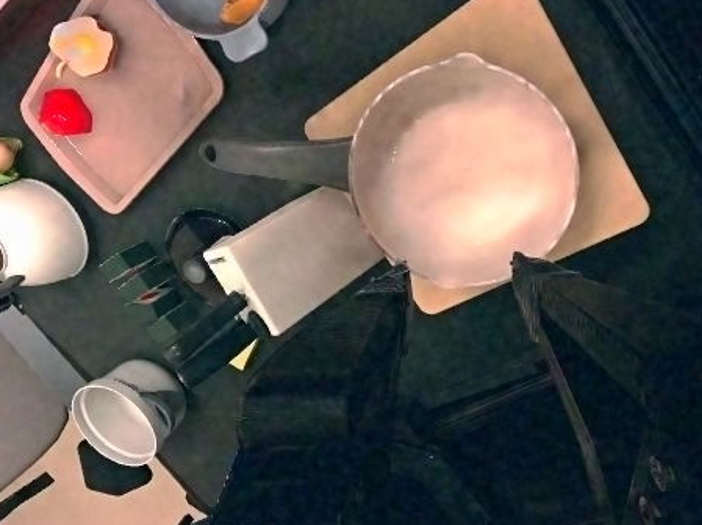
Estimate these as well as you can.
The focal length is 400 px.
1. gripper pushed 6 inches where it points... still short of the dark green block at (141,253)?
yes
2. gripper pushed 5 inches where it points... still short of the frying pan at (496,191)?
no
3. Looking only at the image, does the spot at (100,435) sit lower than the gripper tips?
Yes.
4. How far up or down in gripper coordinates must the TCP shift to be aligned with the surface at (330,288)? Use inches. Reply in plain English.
In the tool frame, the vertical correction needed to align with the surface at (330,288) is 4.1 inches down.
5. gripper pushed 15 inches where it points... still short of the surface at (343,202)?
no
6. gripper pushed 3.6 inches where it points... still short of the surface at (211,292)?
yes
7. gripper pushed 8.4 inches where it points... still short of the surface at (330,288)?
no
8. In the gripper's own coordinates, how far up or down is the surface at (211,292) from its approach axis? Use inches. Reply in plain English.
The up/down offset of the surface at (211,292) from the tool axis, in the tool frame, is 7.7 inches down.
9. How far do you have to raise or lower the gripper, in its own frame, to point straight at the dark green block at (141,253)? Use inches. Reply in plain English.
The gripper should go 6.3 inches down.
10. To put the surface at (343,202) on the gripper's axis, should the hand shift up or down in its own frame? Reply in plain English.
For pointing at the surface at (343,202), the required vertical shift in the tool frame is down.
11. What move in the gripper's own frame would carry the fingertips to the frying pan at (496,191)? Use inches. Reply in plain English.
Shift 1.2 inches to the right, 0.4 inches down and 3.4 inches forward.
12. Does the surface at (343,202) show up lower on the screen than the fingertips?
No.
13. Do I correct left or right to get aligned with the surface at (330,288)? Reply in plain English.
That's left.
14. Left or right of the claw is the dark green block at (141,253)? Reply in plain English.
Left, I think.
